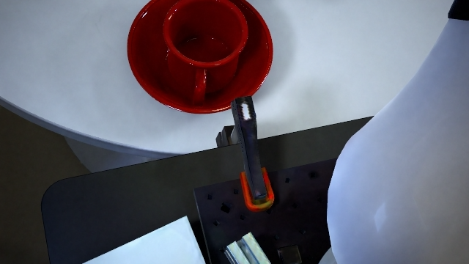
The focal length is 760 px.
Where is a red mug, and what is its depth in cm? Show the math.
Position in the image: (215, 44)
Opposite edges: (167, 53), (240, 53)
Apparent span = 240 − 167 = 73 px
Actual span ≈ 8.4 cm
Distance from the camera = focal length × actual span / apparent span = 760 × 8.4 / 73 = 87.5 cm
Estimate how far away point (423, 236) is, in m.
0.285
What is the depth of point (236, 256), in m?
0.661
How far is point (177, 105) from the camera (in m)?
0.816
